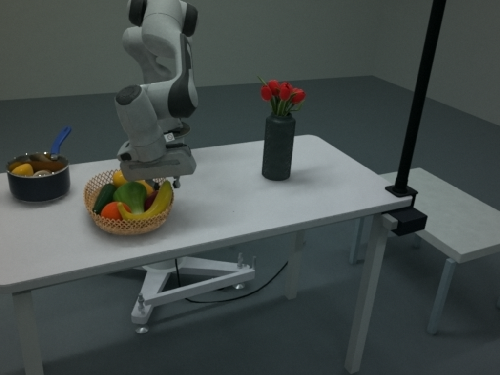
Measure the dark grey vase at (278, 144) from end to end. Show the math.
Real size ≈ 21.1 cm
Edges: (275, 181), (281, 116)
Size in the image = √((281 − 275)² + (181 − 116)²) = 65 px
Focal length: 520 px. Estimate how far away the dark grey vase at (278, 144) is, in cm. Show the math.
Depth = focal length × real size / size in the image = 520 × 21.1 / 65 = 168.8 cm
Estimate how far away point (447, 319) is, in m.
2.260
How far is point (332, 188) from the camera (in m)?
1.635
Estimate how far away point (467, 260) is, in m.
2.012
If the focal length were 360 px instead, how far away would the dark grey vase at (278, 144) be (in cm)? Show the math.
Depth = focal length × real size / size in the image = 360 × 21.1 / 65 = 116.9 cm
